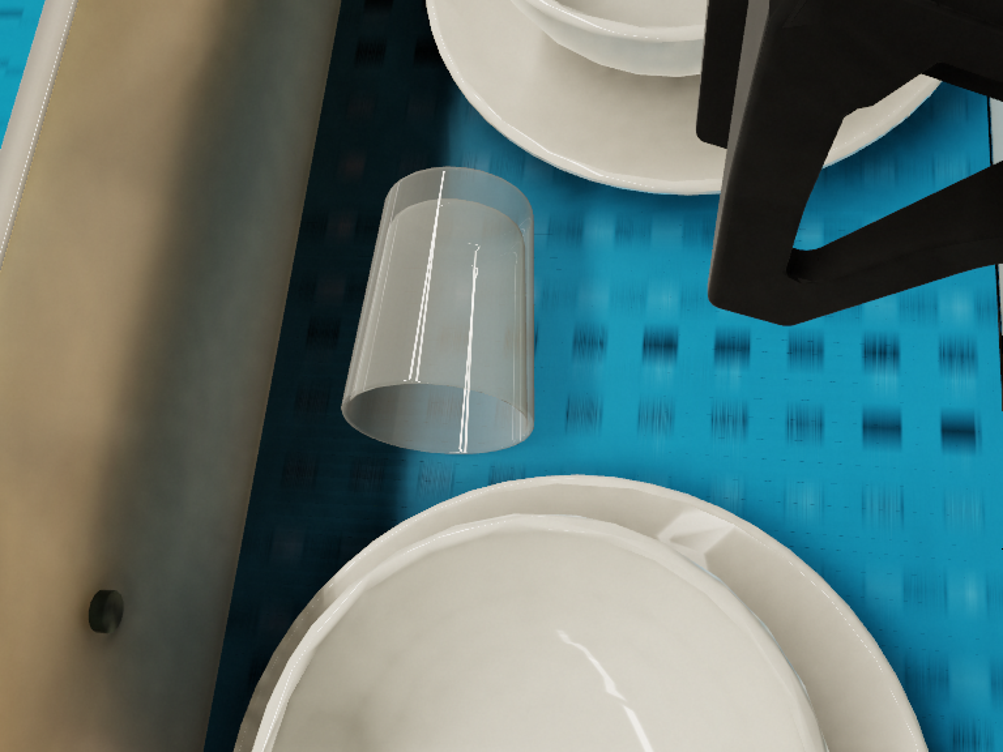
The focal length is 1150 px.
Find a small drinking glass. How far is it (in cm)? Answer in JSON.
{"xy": [445, 325], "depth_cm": 26.9}
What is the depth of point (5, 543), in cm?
21.0
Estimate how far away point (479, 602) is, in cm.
25.9
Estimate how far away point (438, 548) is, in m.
0.240
